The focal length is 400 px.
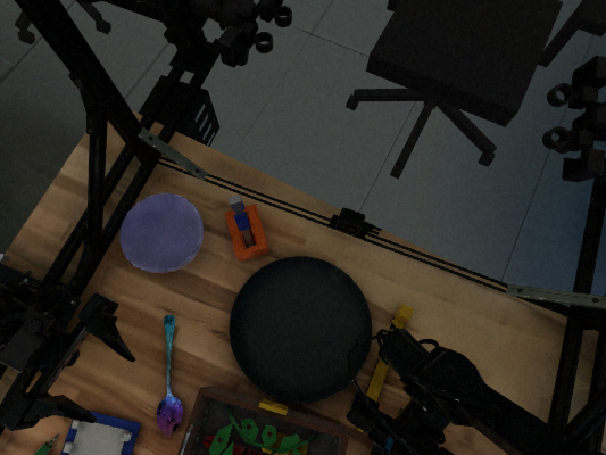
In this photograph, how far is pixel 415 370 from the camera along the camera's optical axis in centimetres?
56.0

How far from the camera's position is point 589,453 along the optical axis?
35.6 centimetres

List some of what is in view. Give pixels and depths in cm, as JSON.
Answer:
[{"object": "green plant", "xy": [290, 440], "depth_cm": 59.8}, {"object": "box", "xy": [247, 404], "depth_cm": 59.5}, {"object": "black round dish", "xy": [296, 305], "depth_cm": 74.5}, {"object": "light purple bowl", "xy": [164, 228], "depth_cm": 78.8}]

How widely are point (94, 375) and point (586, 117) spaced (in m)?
0.929

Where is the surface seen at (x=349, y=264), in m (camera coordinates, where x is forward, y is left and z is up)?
(0.777, -0.089, -0.071)

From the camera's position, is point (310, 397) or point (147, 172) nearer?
point (310, 397)

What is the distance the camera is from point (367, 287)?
76.3 cm

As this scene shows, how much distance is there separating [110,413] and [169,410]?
10.4cm

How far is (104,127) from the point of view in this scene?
0.646 metres

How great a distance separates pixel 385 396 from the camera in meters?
0.701

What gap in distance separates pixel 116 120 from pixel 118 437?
0.534 metres

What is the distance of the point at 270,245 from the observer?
0.788 m

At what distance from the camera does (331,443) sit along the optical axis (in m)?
0.633

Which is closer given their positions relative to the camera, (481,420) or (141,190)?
(481,420)

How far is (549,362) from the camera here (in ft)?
2.374

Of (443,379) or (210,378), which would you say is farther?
(210,378)

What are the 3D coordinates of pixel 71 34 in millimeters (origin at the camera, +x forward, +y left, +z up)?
(517, 306, 254)
